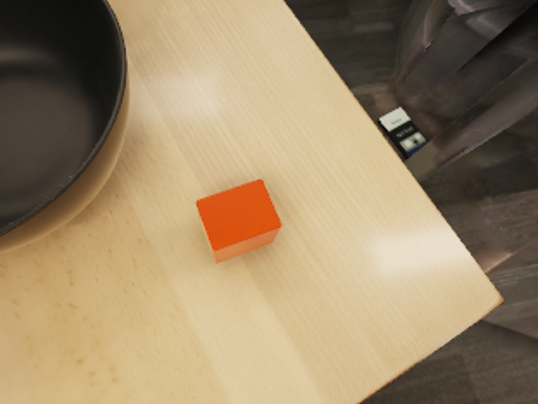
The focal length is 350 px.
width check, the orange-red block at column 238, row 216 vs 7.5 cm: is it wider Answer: No.
